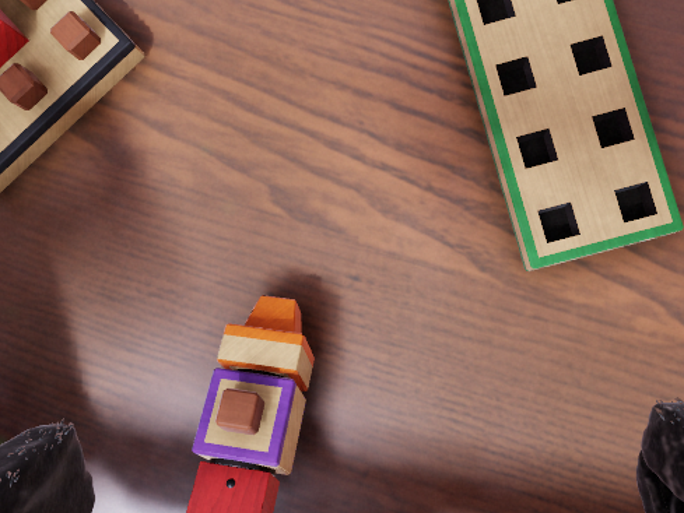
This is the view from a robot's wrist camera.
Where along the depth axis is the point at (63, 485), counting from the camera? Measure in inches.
3.6 in, roughly.
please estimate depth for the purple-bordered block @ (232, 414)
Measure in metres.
The camera is 0.215 m from the purple-bordered block @ (232, 414).
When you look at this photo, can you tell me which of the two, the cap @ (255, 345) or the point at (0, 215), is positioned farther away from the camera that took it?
The point at (0, 215), it's more distant.
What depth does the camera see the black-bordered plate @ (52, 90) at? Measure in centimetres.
Somewhere near 27.9 cm.
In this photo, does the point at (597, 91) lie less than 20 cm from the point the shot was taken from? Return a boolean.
False
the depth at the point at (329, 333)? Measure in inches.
Maybe 10.6 in.
